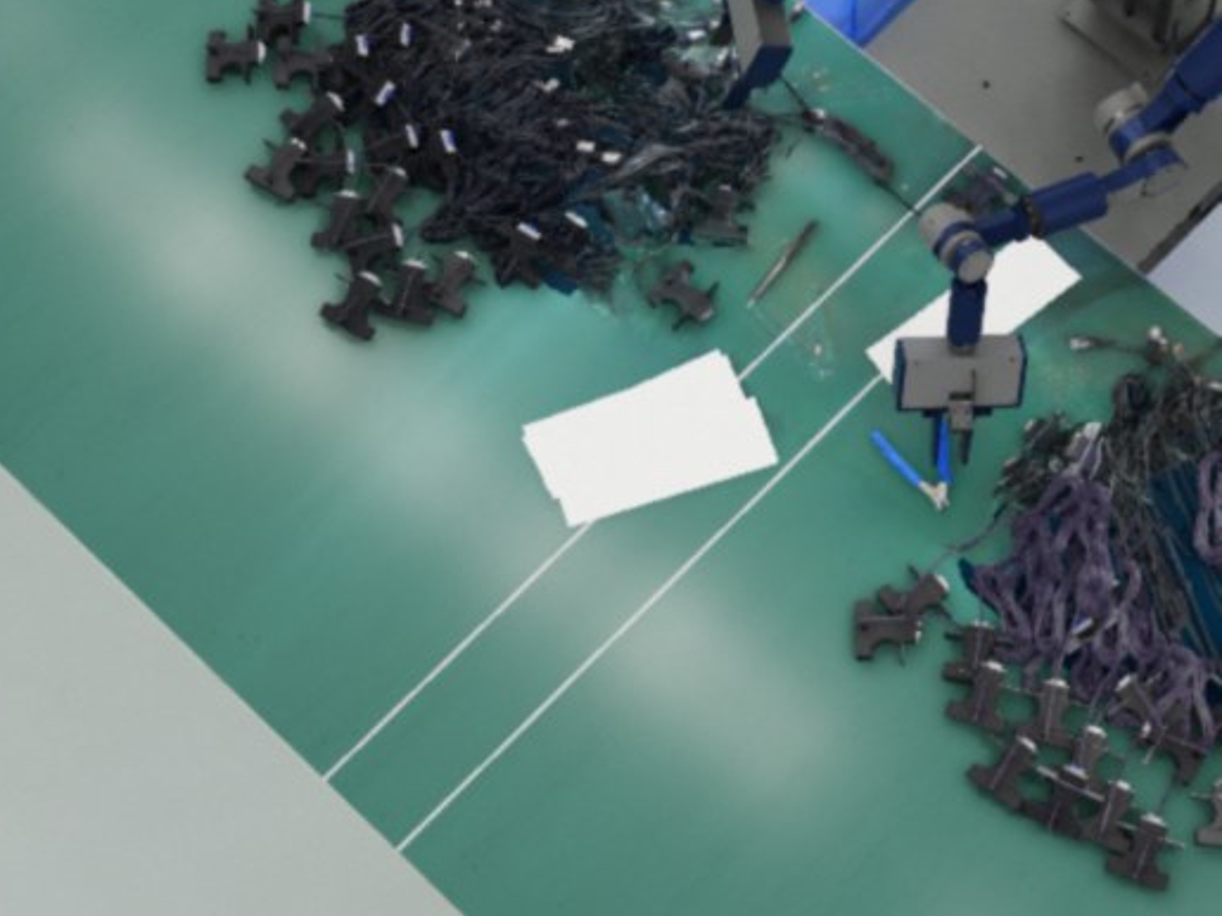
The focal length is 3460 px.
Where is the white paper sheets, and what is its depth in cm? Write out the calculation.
Location: (665, 414)
Edges: (538, 468), (735, 379)
Span in pixels = √((735 − 538)² + (468 − 379)²) = 216 px
Real span ≈ 27.7 cm
Depth = focal length × real span ÷ span in pixels = 3460 × 27.7 ÷ 216 = 443.7 cm
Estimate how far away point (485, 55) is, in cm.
459.0
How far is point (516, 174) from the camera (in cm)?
454.4
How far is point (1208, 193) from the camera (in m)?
4.92
